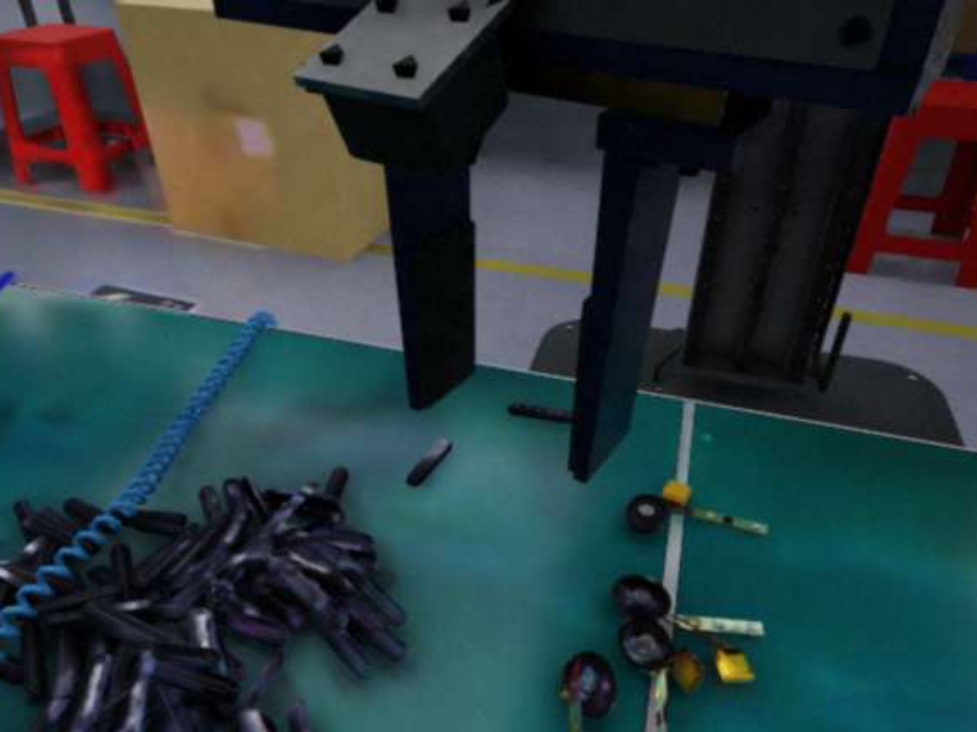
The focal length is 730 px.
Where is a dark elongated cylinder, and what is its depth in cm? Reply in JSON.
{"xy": [362, 581], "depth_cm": 21.9}
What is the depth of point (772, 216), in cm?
75.4
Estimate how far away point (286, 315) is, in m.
1.79
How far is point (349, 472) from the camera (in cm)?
27.9
